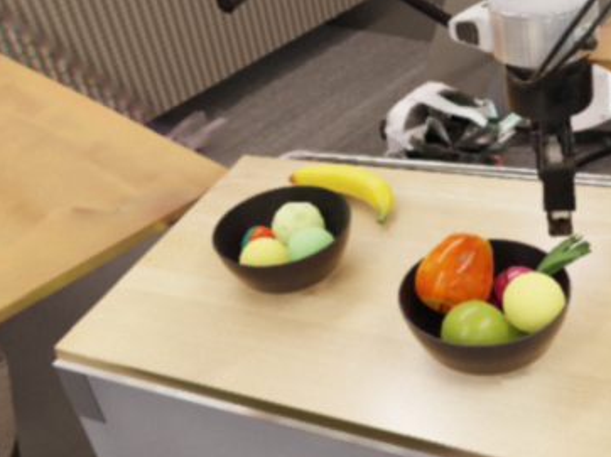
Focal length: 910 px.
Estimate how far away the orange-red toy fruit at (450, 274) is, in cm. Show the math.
True span ≈ 7.7 cm
Endpoints: (416, 274), (492, 274)
Apparent span = 492 − 416 = 76 px
Depth = focal length × true span / apparent span = 910 × 7.7 / 76 = 92.2 cm
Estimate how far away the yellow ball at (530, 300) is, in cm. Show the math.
True span ≈ 5.7 cm
Endpoints: (510, 321), (552, 279)
Apparent span = √((552 − 510)² + (321 − 279)²) = 59 px
Depth = focal length × true span / apparent span = 910 × 5.7 / 59 = 87.9 cm
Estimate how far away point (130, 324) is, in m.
1.09
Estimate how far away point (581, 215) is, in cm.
109.0
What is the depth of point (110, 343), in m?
1.07
